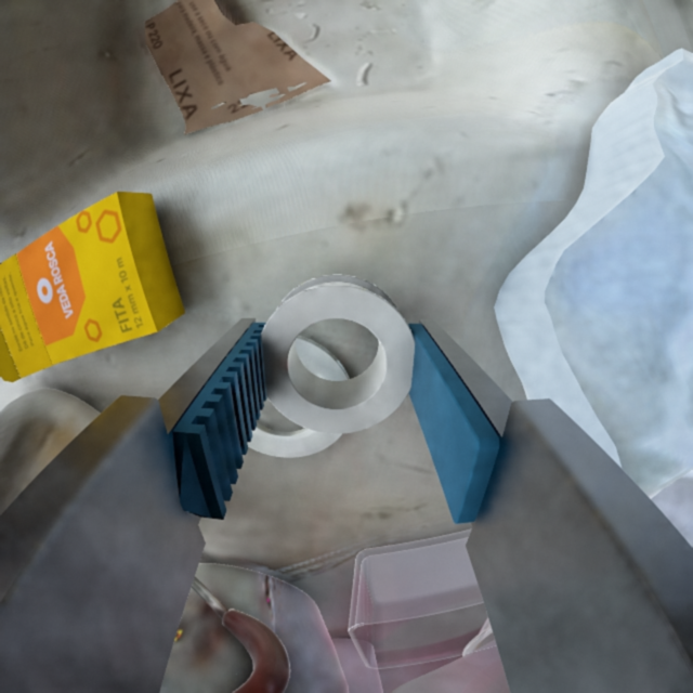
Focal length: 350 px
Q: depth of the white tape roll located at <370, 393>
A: about 81 millimeters
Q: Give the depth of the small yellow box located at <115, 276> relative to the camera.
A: about 84 millimeters
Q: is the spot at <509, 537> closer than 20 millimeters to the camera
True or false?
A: false
